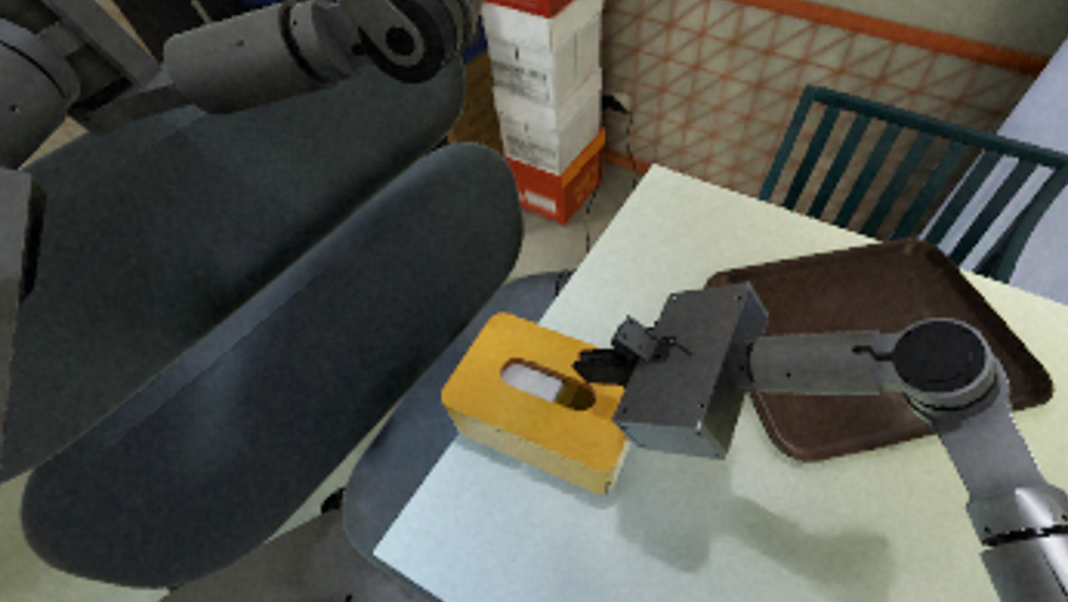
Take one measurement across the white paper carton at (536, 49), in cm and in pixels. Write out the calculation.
Actual size: about 33.4 cm
Opposite edges: (491, 58), (598, 39)
Size in the image = sqrt((598 - 491)^2 + (58 - 39)^2) = 109 px
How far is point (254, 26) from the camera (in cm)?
38.1
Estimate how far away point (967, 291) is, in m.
0.747
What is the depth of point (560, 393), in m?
0.572
